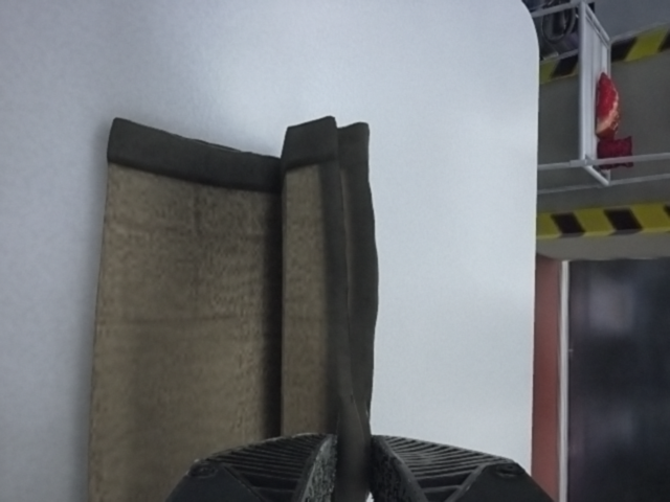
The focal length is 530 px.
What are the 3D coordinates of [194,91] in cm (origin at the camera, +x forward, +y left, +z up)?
(21.8, 5.8, 6.6)

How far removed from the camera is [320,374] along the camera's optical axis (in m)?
0.175

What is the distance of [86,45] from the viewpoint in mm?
186

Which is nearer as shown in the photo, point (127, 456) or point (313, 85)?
point (127, 456)

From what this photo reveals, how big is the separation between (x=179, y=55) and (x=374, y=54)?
0.134 meters

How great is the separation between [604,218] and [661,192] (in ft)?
0.622

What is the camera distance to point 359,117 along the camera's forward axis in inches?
11.68

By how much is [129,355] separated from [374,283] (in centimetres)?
9.1

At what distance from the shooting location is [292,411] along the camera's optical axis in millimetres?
191

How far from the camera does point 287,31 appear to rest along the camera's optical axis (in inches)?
10.15

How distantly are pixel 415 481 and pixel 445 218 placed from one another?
0.274 meters

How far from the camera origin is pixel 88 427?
182mm

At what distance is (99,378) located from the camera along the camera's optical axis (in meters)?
0.179

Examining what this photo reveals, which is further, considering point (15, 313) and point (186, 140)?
point (186, 140)

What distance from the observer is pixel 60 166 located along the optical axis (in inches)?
7.00

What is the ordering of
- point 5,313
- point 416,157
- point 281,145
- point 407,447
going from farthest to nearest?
point 416,157 > point 281,145 > point 5,313 > point 407,447

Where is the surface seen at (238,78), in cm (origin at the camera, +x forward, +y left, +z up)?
(23.5, 4.3, 7.7)

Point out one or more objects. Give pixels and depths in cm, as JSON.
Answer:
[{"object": "rack", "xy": [590, 31], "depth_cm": 174.6}]
